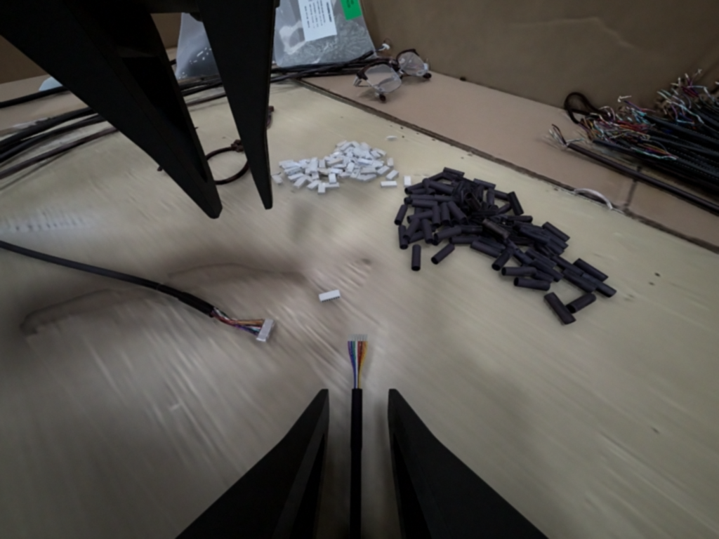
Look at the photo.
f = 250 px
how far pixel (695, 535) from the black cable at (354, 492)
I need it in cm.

14.2

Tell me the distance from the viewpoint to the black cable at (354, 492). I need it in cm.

10.2

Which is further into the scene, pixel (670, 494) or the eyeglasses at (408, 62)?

eyeglasses at (408, 62)

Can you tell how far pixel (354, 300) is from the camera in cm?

16.1

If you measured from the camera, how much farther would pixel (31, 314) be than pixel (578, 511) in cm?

4.7

